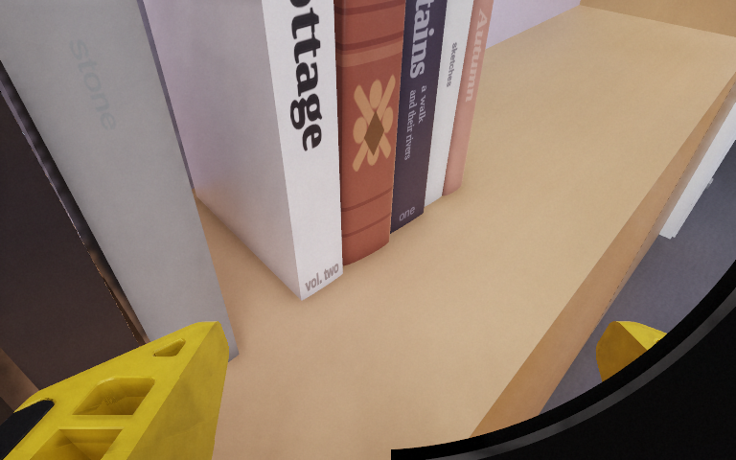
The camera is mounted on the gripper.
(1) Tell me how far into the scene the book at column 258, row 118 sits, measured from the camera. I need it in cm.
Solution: 23.4 cm
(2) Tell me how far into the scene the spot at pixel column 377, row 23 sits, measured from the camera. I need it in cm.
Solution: 23.1 cm
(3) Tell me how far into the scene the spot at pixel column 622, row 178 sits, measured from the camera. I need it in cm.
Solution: 42.8 cm
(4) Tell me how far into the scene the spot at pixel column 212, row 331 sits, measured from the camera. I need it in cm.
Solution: 10.4 cm
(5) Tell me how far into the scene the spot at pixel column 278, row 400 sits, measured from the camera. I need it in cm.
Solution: 25.3 cm
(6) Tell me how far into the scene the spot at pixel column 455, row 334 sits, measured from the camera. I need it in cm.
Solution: 28.9 cm
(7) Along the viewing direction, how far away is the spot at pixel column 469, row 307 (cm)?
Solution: 30.6 cm
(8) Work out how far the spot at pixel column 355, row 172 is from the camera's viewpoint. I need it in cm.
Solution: 28.3 cm
